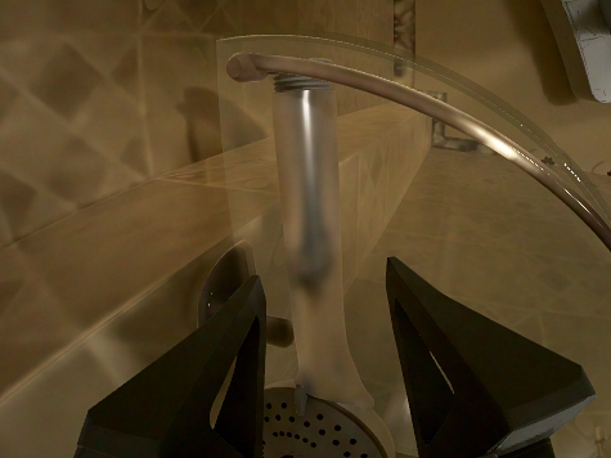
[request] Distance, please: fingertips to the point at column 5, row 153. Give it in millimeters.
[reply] 229 millimetres
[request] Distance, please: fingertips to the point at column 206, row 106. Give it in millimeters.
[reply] 281 millimetres
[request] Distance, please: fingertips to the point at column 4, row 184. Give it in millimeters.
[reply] 227 millimetres
